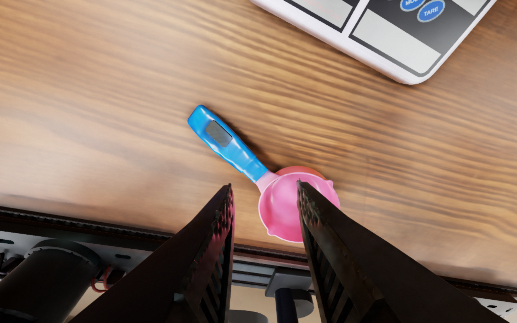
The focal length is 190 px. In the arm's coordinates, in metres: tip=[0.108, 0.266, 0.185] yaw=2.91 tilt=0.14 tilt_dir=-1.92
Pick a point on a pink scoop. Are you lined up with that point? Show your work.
Pink scoop: pixel (284, 205)
Going straight down, the gripper lands at: (259, 133)
Offset right in the picture ~ 0.023 m
Offset up in the picture ~ -0.082 m
Picture right, in the arm's axes = (cos(yaw), sin(yaw)) = (cos(2.91), sin(2.91)) = (-0.973, 0.230)
Picture up, in the arm's axes = (-sin(yaw), cos(yaw)) = (-0.230, -0.973)
Move = offset right * picture right + offset up * picture up = 0.023 * (-0.973, 0.230) + (-0.082) * (-0.230, -0.973) = (-0.004, 0.085) m
New position = tip + move = (0.108, 0.266) + (-0.004, 0.085) = (0.104, 0.351) m
Length of the move = sqrt((-0.004)**2 + 0.085**2) = 0.085 m
Lined up (within 0.02 m)? 0.085 >= 0.02, so no
